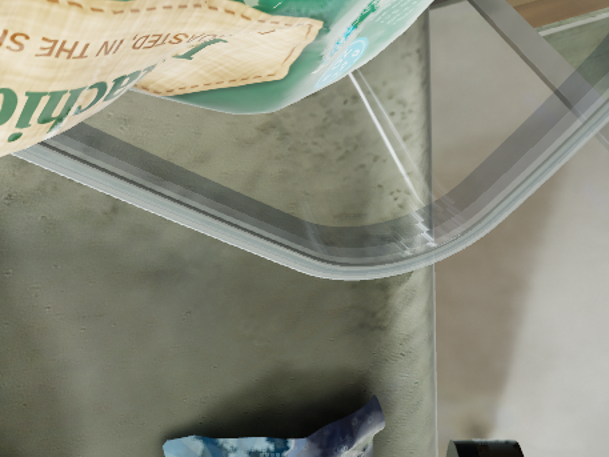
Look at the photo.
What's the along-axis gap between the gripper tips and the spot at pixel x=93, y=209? Approx. 7.3 inches.
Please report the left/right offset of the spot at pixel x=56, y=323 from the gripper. Left 2.1 inches.
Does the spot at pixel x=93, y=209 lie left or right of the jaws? Left.
